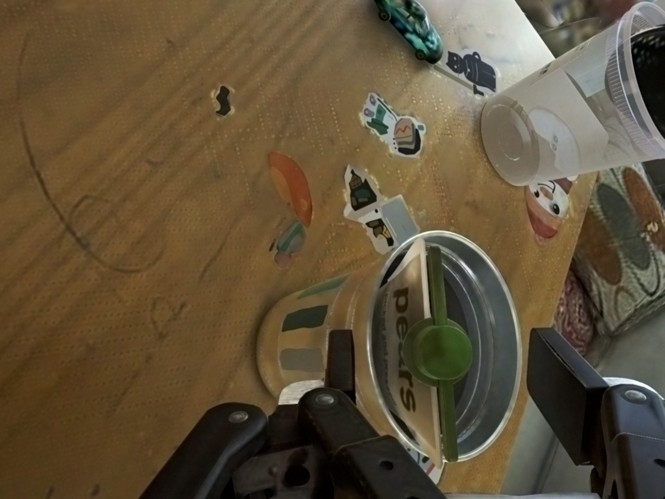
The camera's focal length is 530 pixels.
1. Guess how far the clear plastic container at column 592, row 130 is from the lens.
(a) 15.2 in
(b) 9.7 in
a
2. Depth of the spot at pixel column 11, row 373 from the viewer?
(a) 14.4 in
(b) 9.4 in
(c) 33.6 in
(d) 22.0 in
b
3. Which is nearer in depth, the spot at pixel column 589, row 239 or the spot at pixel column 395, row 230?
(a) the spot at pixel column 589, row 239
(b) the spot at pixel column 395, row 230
b
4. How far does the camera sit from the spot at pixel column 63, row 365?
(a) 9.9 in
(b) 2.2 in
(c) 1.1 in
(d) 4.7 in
a
